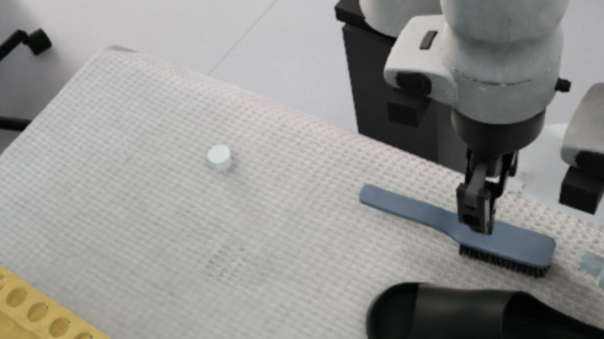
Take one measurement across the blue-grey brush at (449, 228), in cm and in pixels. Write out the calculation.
Real size ~ 19.8 cm
Endpoints: (361, 203), (551, 259)
Apparent size = sqrt((551 - 361)**2 + (259 - 203)**2) = 198 px
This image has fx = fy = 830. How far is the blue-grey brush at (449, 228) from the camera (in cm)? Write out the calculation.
Depth = focal length * real size / apparent size = 830 * 19.8 / 198 = 83.0 cm
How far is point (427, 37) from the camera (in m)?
0.654
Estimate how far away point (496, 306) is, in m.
0.748
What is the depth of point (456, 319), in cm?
76.2
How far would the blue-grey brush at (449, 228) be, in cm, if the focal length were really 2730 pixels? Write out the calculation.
Depth = focal length * real size / apparent size = 2730 * 19.8 / 198 = 273.0 cm
